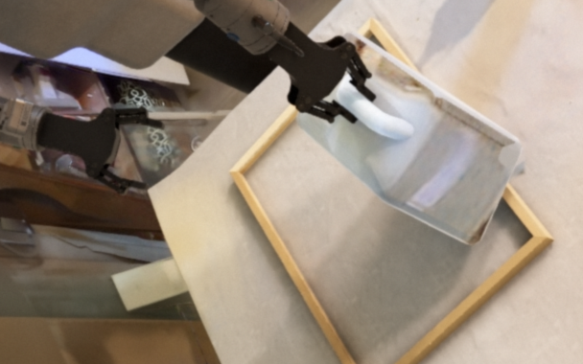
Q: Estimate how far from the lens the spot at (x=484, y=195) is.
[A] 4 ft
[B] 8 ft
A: A
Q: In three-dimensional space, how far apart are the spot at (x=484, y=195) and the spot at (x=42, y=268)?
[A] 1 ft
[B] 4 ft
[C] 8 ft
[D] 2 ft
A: B
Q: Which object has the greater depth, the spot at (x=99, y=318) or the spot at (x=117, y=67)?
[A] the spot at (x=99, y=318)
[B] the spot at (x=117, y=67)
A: B
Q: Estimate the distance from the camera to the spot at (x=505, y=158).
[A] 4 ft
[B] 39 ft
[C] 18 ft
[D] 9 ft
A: A
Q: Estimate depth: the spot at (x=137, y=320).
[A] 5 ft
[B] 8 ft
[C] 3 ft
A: B
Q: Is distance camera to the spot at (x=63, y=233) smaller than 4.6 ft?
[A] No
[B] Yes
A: A
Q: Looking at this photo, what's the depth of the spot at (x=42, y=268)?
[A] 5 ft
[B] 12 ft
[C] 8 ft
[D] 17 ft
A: C
